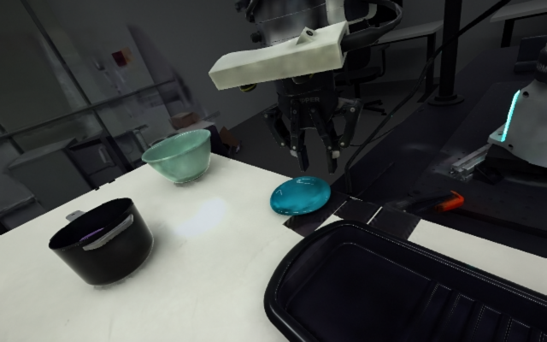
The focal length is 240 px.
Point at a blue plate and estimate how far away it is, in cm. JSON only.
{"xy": [288, 192], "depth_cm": 43.6}
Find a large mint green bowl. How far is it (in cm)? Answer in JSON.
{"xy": [195, 156], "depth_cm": 53.8}
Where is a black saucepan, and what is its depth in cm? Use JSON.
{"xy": [114, 263], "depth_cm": 33.6}
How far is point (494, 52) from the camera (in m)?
1.02
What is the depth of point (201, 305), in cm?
28.6
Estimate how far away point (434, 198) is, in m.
0.35
